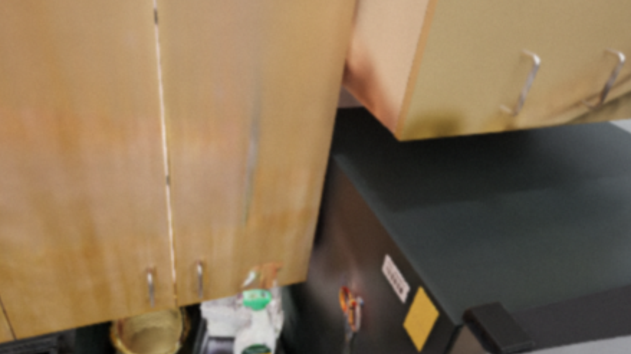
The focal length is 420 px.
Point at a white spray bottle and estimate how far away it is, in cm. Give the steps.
Pixel: (255, 344)
Endpoints: (238, 330), (274, 330)
Size in the image = 274 − 238 = 36 px
True size ≈ 9.1 cm
Distance from the camera = focal length × true size / size in the image = 420 × 9.1 / 36 = 106.2 cm
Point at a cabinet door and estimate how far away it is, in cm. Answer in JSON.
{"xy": [242, 30], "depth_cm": 70.7}
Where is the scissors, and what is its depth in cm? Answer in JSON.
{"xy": [349, 324], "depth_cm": 89.0}
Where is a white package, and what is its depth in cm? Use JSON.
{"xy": [230, 331], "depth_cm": 115.9}
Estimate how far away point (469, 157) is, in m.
0.991
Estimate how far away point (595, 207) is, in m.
0.856
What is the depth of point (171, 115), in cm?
74.9
